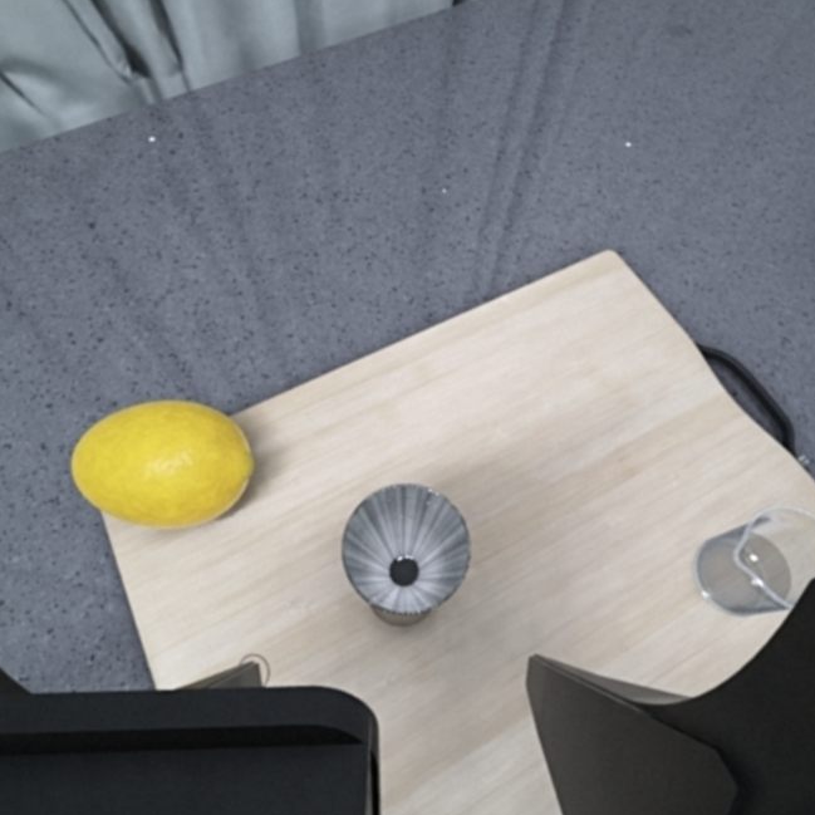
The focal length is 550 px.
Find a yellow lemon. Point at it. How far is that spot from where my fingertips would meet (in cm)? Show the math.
Where the fingertips would meet: pixel (395, 671), depth ≈ 15.2 cm
Yellow lemon: pixel (195, 458), depth ≈ 26.0 cm
Ahead = object depth - fingertip depth = 26.0 - 15.2 = 10.8 cm
Right of the fingertips ≈ -9.9 cm
Down from the fingertips ≈ -4.7 cm
Distance = √(ahead² + right² + down²) = √(10.8² + (-9.9)² + (-4.7)²) = 15.4 cm
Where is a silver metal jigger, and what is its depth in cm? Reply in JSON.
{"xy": [415, 568], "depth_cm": 24.6}
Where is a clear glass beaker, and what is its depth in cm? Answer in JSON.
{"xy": [775, 553], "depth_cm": 29.2}
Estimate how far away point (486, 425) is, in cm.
34.2
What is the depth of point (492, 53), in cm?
53.6
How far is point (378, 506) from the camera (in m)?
0.21
